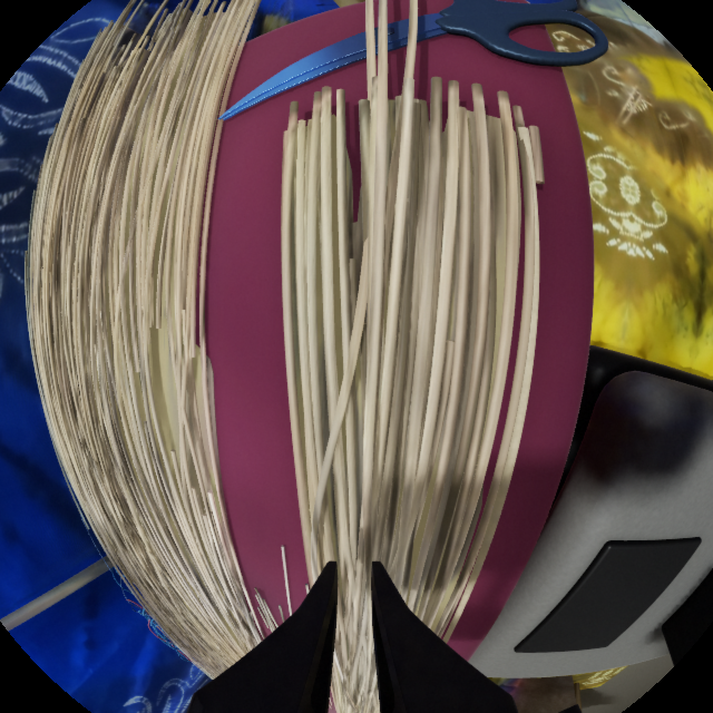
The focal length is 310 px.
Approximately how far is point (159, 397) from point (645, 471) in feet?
1.134

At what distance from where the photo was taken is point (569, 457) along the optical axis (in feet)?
0.804

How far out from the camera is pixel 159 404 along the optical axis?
0.517ft

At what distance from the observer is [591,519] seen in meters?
0.176

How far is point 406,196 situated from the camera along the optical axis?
0.280 feet

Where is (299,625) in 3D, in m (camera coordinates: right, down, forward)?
(-0.014, 0.066, 0.054)

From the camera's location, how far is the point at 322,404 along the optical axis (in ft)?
0.394

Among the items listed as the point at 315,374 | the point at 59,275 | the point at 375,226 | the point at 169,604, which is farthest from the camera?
the point at 169,604

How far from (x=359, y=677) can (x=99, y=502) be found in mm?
262

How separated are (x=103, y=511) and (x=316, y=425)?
228mm

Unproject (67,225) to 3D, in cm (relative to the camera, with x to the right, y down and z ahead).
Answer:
(-19.4, -8.8, 12.6)

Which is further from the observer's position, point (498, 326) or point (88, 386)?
point (88, 386)

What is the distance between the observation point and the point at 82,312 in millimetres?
144

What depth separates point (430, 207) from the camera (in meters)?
0.084

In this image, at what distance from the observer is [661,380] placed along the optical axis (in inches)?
6.30

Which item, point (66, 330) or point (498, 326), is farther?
point (66, 330)
